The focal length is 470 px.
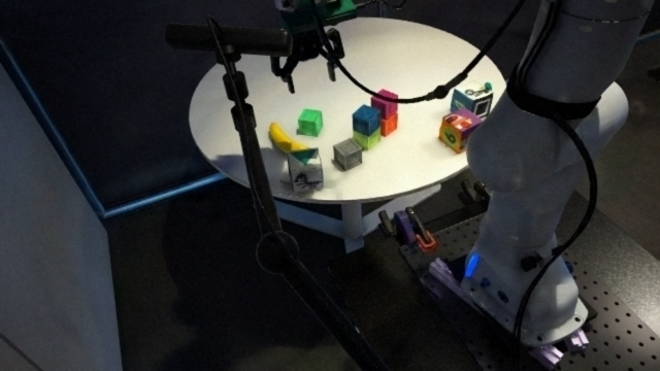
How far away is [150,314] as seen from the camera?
1816mm

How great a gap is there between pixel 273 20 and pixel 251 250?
0.969m

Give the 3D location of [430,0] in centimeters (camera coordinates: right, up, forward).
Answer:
(46.0, 84.7, 215.3)

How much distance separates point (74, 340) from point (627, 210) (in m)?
2.135

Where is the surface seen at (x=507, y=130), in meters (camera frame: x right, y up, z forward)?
(0.223, 0.069, 0.590)

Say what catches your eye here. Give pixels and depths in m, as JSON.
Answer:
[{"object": "white toy cube", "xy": [309, 173], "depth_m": 1.141}, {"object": "blue cube", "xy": [366, 126], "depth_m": 1.225}, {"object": "gray cube", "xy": [352, 157], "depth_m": 1.214}, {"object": "orange cube", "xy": [391, 125], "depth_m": 1.313}]

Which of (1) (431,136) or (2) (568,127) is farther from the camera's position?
(1) (431,136)

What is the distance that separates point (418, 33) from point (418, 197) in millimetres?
731

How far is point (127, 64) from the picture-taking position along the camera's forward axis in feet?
5.970

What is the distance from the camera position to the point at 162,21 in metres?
1.770

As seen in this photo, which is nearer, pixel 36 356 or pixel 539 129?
pixel 539 129

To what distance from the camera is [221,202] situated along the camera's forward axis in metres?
2.224

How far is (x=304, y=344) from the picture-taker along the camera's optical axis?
1.685 m

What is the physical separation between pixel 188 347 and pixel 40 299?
2.071ft

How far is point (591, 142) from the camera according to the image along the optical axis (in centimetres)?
63.1

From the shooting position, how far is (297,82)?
1551 mm

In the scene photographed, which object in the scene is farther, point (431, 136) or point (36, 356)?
point (431, 136)

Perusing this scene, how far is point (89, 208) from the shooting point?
1959 millimetres
